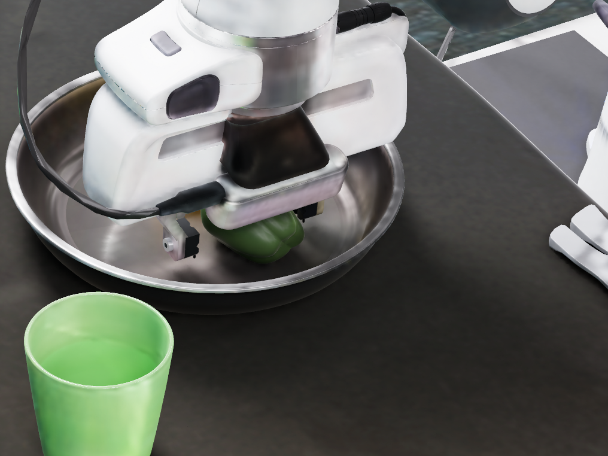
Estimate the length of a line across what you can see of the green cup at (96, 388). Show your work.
True span: about 6.9 cm
Edges: (32, 398), (167, 378)
Span in the image = sqrt((167 - 32)^2 + (398 - 378)^2) = 136 px
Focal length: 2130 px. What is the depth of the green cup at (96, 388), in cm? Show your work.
Distance from the camera = focal length * true span / span in the image = 2130 * 6.9 / 136 = 108.1 cm
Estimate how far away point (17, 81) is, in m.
1.220
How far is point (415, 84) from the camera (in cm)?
144.6
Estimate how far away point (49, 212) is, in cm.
128.8
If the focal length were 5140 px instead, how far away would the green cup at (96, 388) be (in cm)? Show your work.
Distance from the camera = focal length * true span / span in the image = 5140 * 6.9 / 136 = 260.8 cm
